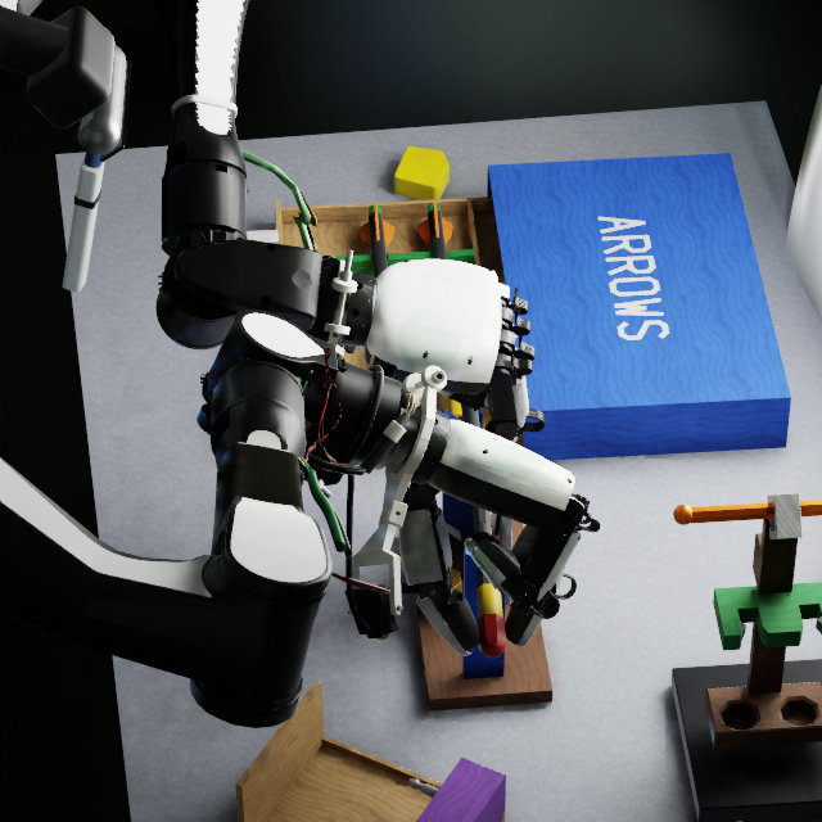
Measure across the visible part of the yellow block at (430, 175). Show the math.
Real size ~ 4.5 cm
Edge pixels: (397, 170), (449, 178)
Size in pixels = sqrt((449 - 397)**2 + (178 - 170)**2) = 53 px
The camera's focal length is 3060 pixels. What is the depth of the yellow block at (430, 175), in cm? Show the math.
Distance = focal length * real size / size in pixels = 3060 * 4.5 / 53 = 259.8 cm
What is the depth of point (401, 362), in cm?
202.7
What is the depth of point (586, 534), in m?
2.25
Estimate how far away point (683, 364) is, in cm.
231.2
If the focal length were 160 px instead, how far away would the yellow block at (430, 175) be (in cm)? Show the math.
Distance = focal length * real size / size in pixels = 160 * 4.5 / 53 = 13.6 cm
